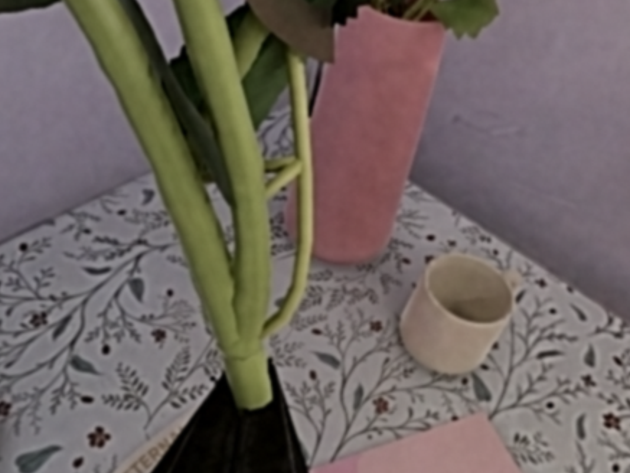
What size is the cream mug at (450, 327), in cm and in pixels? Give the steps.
Physical size ≈ 11.9 cm
Opposite edges: (430, 369), (484, 260)
Apparent size = √((484 − 430)² + (369 − 260)²) = 122 px
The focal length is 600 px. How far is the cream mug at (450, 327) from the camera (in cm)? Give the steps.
Depth = focal length × physical size ÷ apparent size = 600 × 11.9 ÷ 122 = 58.5 cm
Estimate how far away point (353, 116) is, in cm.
53.8
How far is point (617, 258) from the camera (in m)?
0.746
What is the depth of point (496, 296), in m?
0.595
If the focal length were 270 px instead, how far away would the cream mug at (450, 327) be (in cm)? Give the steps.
Depth = focal length × physical size ÷ apparent size = 270 × 11.9 ÷ 122 = 26.3 cm
